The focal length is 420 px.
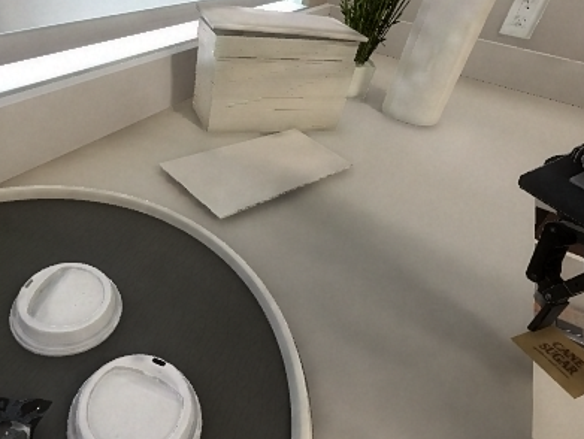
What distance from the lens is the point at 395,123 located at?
35.47 inches

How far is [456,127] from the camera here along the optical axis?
37.27 inches

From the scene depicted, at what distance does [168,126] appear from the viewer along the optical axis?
0.686 metres

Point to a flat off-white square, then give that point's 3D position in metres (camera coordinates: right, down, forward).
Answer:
(217,188), at (-0.105, -0.042, 0.550)

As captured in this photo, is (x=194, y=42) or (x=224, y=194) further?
(x=194, y=42)

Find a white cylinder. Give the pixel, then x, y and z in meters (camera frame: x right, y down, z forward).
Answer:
[447,5], at (0.250, -0.369, 0.786)

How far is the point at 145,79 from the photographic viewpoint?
25.58 inches

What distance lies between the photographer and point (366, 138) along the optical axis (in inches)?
32.02

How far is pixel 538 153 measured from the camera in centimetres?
91.9

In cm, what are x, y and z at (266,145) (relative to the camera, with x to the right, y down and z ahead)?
(-4.9, -12.0, 68.1)

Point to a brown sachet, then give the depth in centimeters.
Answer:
[578,371], 42.0 centimeters

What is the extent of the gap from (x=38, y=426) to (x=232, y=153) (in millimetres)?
453

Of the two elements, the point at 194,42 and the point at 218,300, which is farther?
the point at 194,42

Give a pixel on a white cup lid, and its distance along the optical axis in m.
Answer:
(64, 318), 0.307 m

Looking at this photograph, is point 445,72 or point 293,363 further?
point 445,72

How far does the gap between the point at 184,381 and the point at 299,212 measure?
315 millimetres

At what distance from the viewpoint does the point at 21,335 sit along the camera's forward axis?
0.970 feet

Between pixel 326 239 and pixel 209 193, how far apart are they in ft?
0.514

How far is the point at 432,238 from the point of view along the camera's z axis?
1.961ft

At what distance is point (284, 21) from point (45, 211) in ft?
1.537

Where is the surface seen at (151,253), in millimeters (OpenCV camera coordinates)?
(-146, 33, 412)
